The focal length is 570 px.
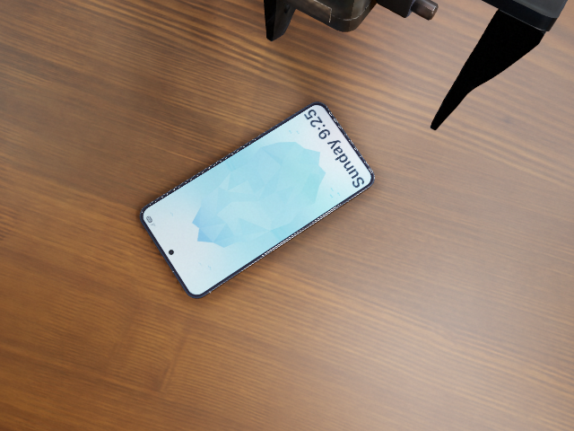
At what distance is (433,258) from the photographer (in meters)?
0.378

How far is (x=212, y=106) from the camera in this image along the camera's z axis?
1.299 feet

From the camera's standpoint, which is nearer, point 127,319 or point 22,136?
point 127,319

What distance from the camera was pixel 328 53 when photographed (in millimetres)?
408

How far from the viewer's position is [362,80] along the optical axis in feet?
1.328

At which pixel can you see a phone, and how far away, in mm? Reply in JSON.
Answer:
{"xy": [265, 210], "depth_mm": 373}

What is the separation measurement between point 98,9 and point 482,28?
28.0 centimetres

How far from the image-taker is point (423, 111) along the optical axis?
401mm

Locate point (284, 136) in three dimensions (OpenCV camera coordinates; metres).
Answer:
(-0.002, -0.053, 0.383)

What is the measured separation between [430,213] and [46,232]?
0.256 metres

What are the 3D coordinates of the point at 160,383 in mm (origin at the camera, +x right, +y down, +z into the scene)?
(-79, 105, 354)

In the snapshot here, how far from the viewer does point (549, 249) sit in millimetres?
382

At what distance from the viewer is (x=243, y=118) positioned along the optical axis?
1.296 ft

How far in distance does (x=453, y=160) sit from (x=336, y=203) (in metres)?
0.090

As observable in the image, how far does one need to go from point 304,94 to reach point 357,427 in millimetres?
225

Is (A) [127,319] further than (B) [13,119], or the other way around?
(B) [13,119]

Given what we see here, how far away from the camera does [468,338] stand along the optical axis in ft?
1.205
